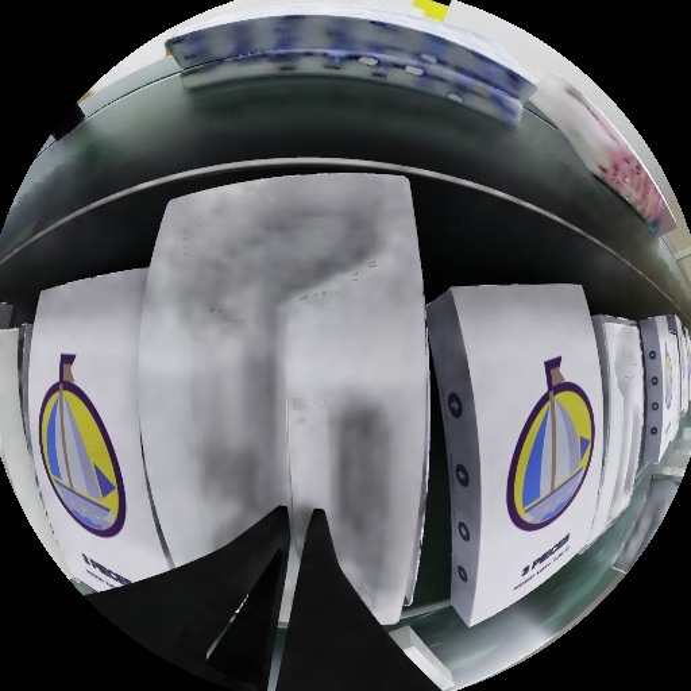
depth of the white rectangular tray at (628,340) relative to pixel (78,390), how much more
Use inches. Number only.
Answer:
2.4
Is the white printed box at (495,456) out past 2 inches from the camera? True or false?
Answer:
True.
What's the depth of pixel (405,420) in this frame, in inches? Number only.
Answer:
2.5
